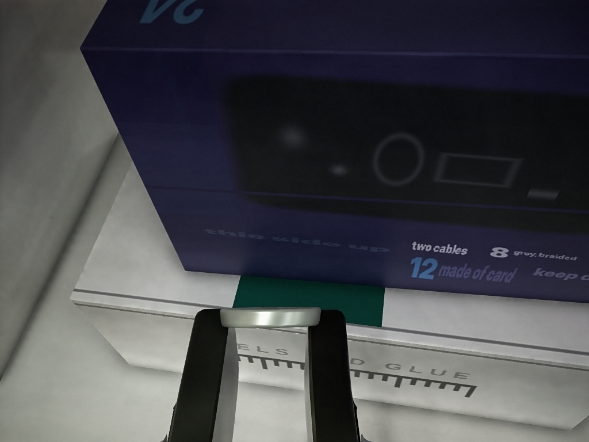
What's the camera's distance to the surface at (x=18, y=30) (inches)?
I'd estimate 10.5 in.
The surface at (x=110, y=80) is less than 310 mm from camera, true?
Yes.
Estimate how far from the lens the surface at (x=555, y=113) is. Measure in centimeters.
About 12.6 cm from the camera.
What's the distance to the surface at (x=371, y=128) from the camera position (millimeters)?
The surface at (x=371, y=128) sits about 138 mm away.
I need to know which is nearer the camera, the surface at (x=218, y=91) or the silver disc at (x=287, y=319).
It's the silver disc at (x=287, y=319).
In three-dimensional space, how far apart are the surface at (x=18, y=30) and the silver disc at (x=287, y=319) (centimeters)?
Around 24.7 cm.
